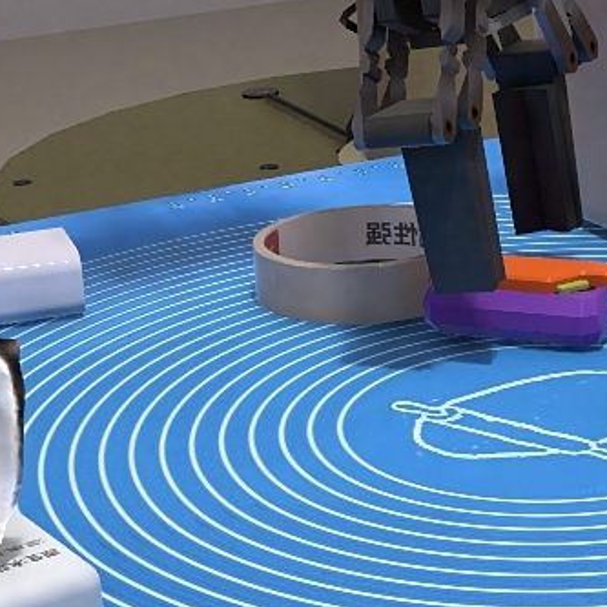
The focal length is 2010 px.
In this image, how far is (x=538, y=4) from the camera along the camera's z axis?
0.70 m

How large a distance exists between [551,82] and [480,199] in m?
0.08

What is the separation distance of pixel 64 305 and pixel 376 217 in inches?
5.23

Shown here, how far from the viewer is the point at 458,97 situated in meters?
0.65

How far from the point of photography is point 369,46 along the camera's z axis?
0.66m

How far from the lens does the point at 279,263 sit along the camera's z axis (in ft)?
2.45

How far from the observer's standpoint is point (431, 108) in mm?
647

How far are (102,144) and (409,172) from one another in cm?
74.1

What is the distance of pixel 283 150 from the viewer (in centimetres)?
133.7

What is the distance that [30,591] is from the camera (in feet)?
1.45

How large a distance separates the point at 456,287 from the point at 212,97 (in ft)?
2.80

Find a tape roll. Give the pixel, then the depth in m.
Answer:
[318, 241], 0.810 m

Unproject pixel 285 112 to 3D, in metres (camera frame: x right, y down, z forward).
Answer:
(-0.013, -0.138, 1.447)

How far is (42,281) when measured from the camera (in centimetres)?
76.3

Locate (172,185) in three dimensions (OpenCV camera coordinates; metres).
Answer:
(-0.083, -0.075, 1.271)
